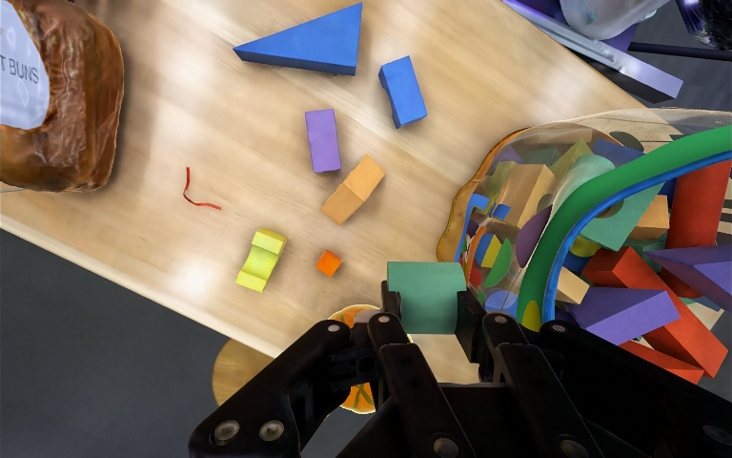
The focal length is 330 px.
will need to grip the blue block at (398, 83), how wide is it
Use inches. Answer in a sentence.
The real width of the blue block at (398, 83) is roughly 1.6 in.
will need to grip the light orange block at (366, 173), how wide is it
Use inches. Answer in a sentence.
The real width of the light orange block at (366, 173) is roughly 1.5 in.
will need to grip the yellow block at (250, 277), how wide is it
Use inches. Answer in a sentence.
The real width of the yellow block at (250, 277) is roughly 1.5 in.
Is the blue block at (398, 83) or the purple wedge at (693, 266) the nearer one? Answer in a sentence.
Of the two, the blue block at (398, 83) and the purple wedge at (693, 266), the one nearest the camera is the purple wedge.
From the image, estimate how long the light orange block at (366, 173) really is. Use inches. Answer in a sentence.
Based on the photo, the length of the light orange block at (366, 173) is estimated at 3.9 in.
What is the longest measurement of the blue block at (398, 83)? Use inches. Answer in a sentence.
A ruler laid along the blue block at (398, 83) would read about 3.0 in.
Who's closer to the camera, the yellow block at (250, 277) or the toy bag at (532, 235)? Answer in a sentence.
Checking the yellow block at (250, 277) against the toy bag at (532, 235), the one with less depth is the toy bag.
